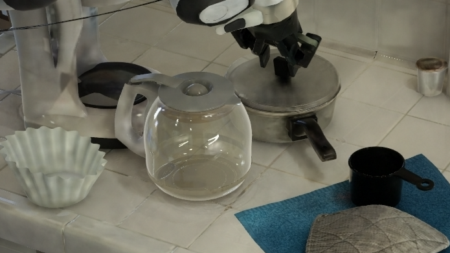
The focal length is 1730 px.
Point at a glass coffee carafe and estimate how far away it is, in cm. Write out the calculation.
Location: (207, 142)
Edges: (183, 73), (183, 199)
Apparent size = 199 - 73 = 126 px
Real size ≈ 17.4 cm
Distance = focal length * real size / apparent size = 1730 * 17.4 / 126 = 238.9 cm
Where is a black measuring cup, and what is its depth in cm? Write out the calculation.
Location: (376, 173)
Edges: (349, 176), (420, 176)
Apparent size = 420 - 349 = 71 px
Real size ≈ 9.9 cm
Distance = focal length * real size / apparent size = 1730 * 9.9 / 71 = 241.2 cm
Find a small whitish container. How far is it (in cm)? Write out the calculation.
Location: (434, 74)
Edges: (431, 56), (431, 96)
Apparent size = 96 - 56 = 40 px
Real size ≈ 6.1 cm
Distance = focal length * real size / apparent size = 1730 * 6.1 / 40 = 263.8 cm
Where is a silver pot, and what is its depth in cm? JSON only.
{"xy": [313, 118], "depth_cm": 248.5}
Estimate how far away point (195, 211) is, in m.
2.38
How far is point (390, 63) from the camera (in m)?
2.72
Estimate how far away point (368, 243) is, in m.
2.24
